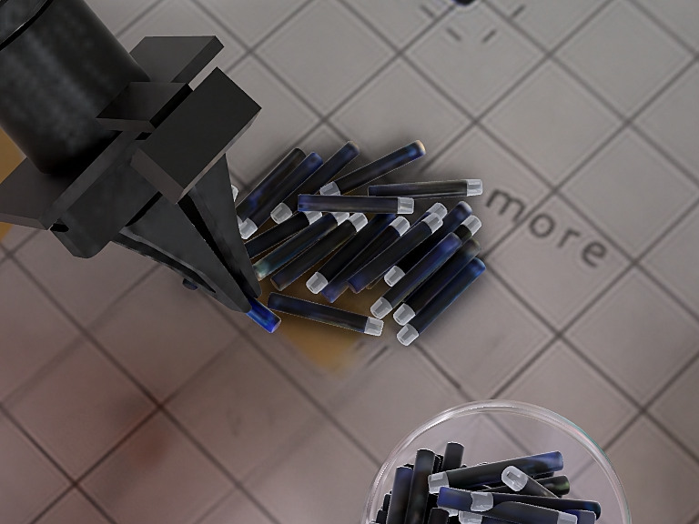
Distance between point [157, 160] and the dark ink cartridge at [301, 236] please
Use a full sentence.
Answer:
The real-world distance between point [157, 160] and the dark ink cartridge at [301, 236] is approximately 0.197 meters.
how far apart point [162, 50] and point [155, 147]
Use a full sentence.
Answer:
Measured in 3D, the distance from point [162, 50] to point [155, 147] is 0.117 meters.
In this photo, does point [162, 50] lie less than 1.4 meters from the point the shot was taken from?
Answer:
Yes.
The dark ink cartridge at [301, 236] is it farther from camera than point [562, 510]?
Answer:
Yes.
Say the depth of point [15, 40]. Use a full sentence.
Answer:
The depth of point [15, 40] is 0.814 meters.
Please estimate how far point [15, 40] lies from point [77, 148]. Use a full sentence.
Answer:
Point [15, 40] and point [77, 148] sit about 0.049 meters from each other.
How far are point [562, 510] and point [116, 95] from each other? Use a full sentence.
Answer:
The distance separating point [562, 510] and point [116, 95] is roughly 0.231 meters.
